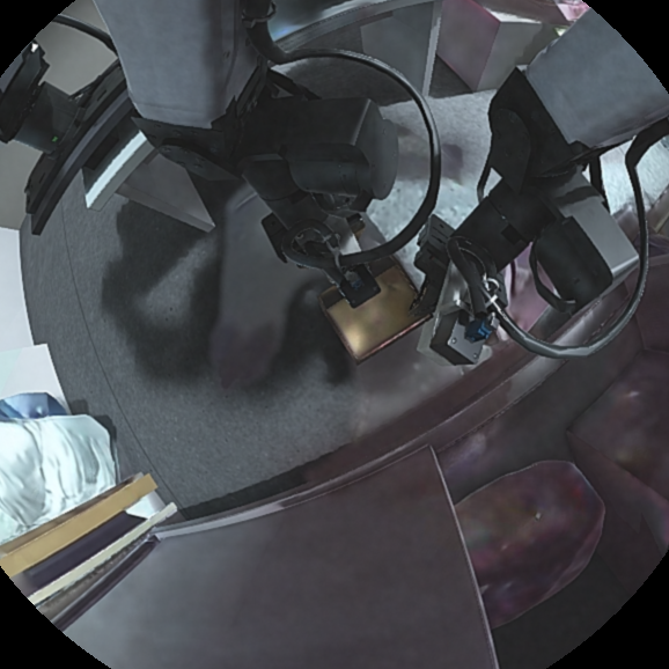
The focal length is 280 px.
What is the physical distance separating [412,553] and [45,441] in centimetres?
62.3

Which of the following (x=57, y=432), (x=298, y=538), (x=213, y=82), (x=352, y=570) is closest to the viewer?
(x=213, y=82)

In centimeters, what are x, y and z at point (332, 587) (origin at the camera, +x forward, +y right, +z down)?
(16.0, 0.0, 19.9)

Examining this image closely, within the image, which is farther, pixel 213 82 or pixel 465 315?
pixel 465 315

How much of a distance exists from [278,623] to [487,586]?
0.195 meters

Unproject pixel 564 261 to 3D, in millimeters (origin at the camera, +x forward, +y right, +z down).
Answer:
(142, 156, -47)

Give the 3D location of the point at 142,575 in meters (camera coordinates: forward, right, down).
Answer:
(0.255, -0.298, 0.390)

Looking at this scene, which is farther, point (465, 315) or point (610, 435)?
point (610, 435)

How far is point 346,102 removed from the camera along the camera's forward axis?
0.121 meters

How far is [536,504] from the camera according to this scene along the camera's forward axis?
19.7cm

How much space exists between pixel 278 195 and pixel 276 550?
35.5 centimetres

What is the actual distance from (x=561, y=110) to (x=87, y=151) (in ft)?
1.147

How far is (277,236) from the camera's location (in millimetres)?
272

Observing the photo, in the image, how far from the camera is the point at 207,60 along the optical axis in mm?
59

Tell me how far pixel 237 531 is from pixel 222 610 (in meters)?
0.169

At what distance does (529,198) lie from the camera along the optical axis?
15.6 cm

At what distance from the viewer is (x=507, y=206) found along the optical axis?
6.76 inches

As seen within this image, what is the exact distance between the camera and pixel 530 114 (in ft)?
0.301

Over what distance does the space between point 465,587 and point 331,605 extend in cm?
9.9

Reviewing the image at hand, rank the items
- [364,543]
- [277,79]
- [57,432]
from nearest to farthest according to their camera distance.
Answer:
[277,79] → [364,543] → [57,432]

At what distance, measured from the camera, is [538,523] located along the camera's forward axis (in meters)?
0.180

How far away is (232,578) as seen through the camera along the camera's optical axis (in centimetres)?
21.4
